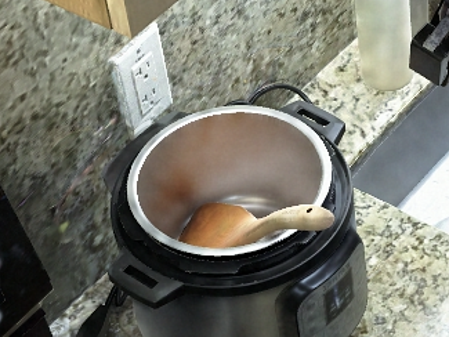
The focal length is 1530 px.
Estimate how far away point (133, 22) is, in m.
1.072
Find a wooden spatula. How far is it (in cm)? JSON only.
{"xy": [205, 225], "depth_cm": 158.7}
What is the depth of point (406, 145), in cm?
188.9
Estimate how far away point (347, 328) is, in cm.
151.7
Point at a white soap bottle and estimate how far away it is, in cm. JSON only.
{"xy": [380, 65], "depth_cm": 183.3}
